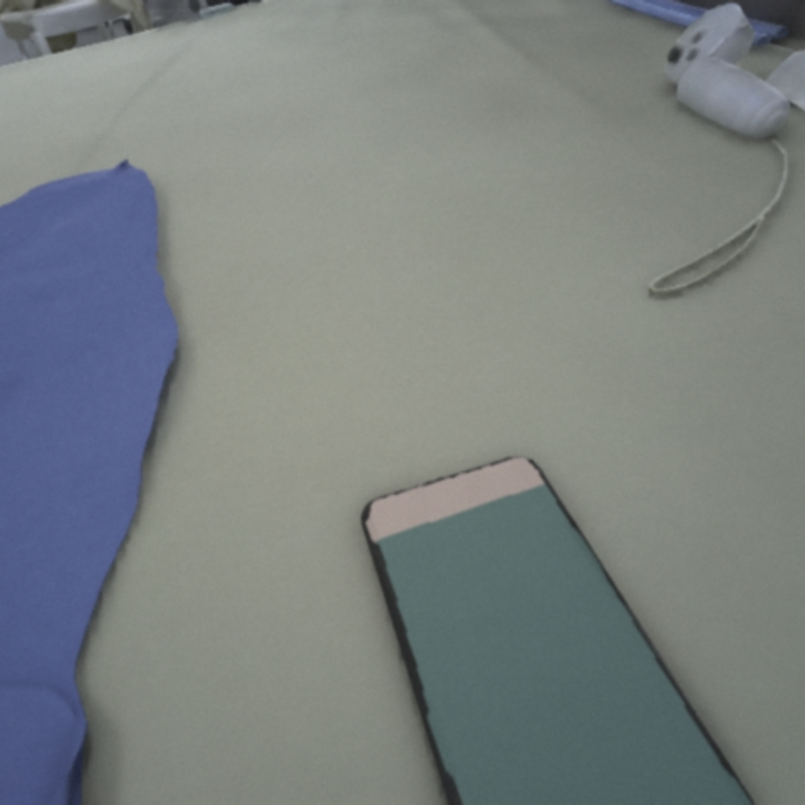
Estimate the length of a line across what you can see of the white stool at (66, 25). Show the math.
True size ≈ 27.6 cm
Endpoints: (6, 38), (125, 14)
Size in the image = √((125 − 6)² + (38 − 14)²) = 121 px
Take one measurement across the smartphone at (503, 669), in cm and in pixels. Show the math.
True size ≈ 7.4 cm
Endpoints: (414, 697), (642, 626)
Size in the image = √((642 − 414)² + (697 − 626)²) = 239 px
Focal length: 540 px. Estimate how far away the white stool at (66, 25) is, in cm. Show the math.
Depth = focal length × true size ÷ size in the image = 540 × 27.6 ÷ 121 = 123.2 cm
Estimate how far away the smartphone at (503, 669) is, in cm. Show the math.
Depth = focal length × true size ÷ size in the image = 540 × 7.4 ÷ 239 = 16.7 cm
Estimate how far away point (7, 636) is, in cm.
19.7
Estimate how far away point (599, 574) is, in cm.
18.0
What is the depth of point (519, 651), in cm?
16.6
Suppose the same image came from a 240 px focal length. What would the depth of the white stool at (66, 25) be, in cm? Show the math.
Depth = focal length × true size ÷ size in the image = 240 × 27.6 ÷ 121 = 54.7 cm
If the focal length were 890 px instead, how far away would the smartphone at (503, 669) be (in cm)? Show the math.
Depth = focal length × true size ÷ size in the image = 890 × 7.4 ÷ 239 = 27.6 cm
